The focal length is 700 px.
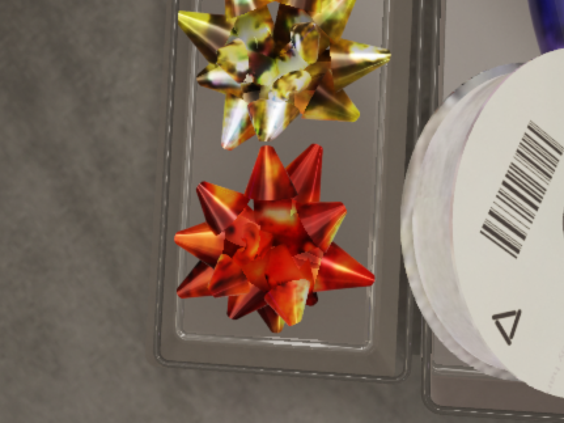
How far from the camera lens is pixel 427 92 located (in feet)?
0.805

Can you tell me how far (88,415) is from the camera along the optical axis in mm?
245

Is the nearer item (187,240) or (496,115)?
(496,115)

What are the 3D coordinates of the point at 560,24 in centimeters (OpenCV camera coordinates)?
(7.4, -5.0, 18.9)

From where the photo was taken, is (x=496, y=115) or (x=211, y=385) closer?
(x=496, y=115)

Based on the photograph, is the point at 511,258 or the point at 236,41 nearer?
the point at 511,258

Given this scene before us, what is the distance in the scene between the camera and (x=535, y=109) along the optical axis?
16.2 centimetres

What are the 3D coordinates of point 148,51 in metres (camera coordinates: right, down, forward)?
(-0.048, -0.058, 0.248)

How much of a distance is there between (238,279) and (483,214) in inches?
3.43

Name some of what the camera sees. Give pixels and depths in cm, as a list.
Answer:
- red bow (285, 228): 23.5 cm
- gold bow (264, 56): 23.2 cm

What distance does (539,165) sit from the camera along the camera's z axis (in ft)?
0.531

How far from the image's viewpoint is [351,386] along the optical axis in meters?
0.243

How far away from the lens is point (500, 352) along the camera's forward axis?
0.514 ft

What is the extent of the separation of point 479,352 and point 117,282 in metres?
0.131

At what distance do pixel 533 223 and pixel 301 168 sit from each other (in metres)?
0.083

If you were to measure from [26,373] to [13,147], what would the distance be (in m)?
0.082

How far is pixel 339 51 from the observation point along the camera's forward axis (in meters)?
0.223

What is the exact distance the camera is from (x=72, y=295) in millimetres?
247
